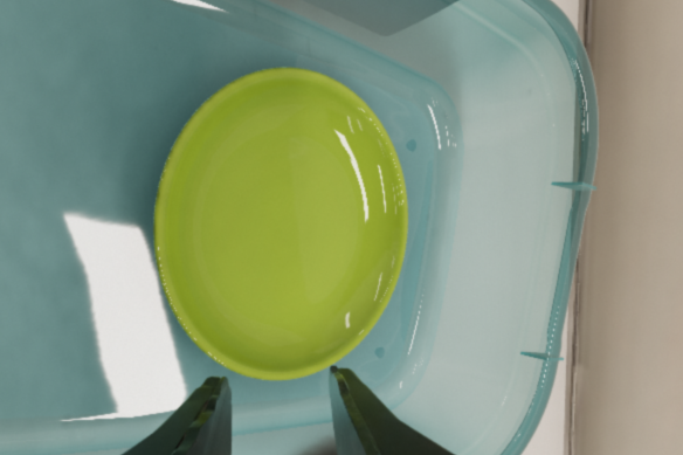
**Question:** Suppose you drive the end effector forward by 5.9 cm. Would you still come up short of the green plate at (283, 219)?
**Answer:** Yes.

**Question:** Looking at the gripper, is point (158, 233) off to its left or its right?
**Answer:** Left, as far as I can tell.

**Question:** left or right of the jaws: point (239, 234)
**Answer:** I'd say left.

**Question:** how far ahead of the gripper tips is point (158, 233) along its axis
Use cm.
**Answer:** Roughly 9.3 cm.

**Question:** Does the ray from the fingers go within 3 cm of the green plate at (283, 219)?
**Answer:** No.

